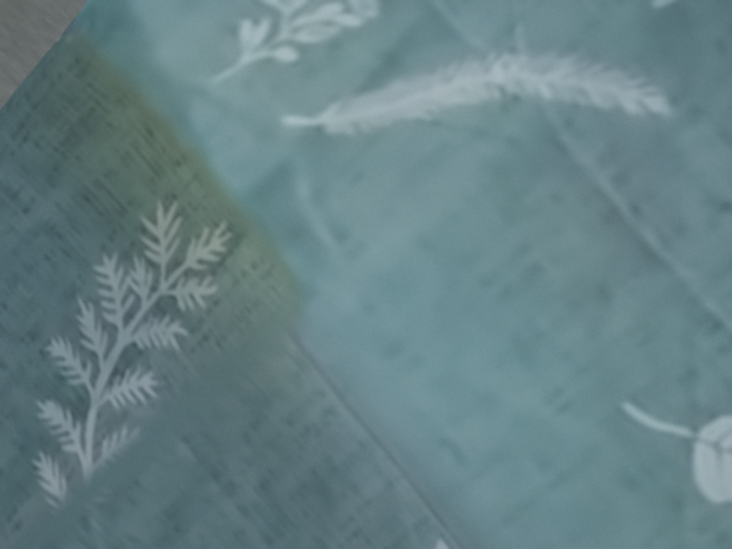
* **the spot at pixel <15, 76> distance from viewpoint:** 2.12 meters.
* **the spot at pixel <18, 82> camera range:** 2.11 meters.
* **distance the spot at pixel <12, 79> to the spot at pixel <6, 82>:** 0.04 meters.
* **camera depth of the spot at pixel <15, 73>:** 2.13 meters.
